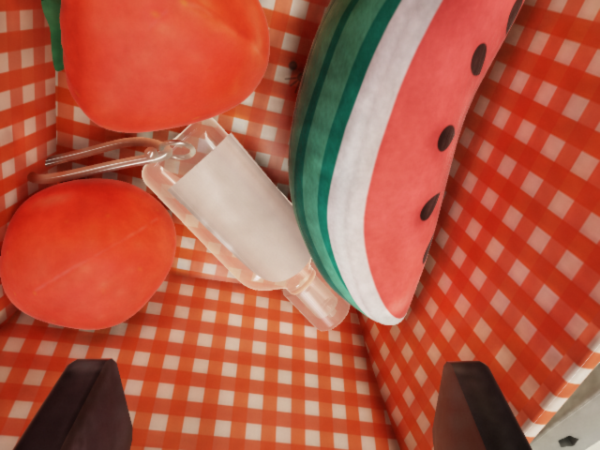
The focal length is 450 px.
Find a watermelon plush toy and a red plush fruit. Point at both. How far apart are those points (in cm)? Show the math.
Watermelon plush toy: pixel (382, 63), depth ≈ 10.7 cm
Red plush fruit: pixel (71, 274), depth ≈ 13.4 cm
Difference in the image plane ≈ 10.1 cm
Depth difference = 13.4 - 10.7 = 2.7 cm
Total distance = √(difference in the image plane² + depth difference²) = √(10.1² + 2.7²) = 10.5 cm
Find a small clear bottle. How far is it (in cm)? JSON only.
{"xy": [251, 249], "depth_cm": 16.4}
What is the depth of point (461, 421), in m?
0.07
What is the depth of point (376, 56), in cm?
10.6
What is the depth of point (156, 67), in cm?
10.6
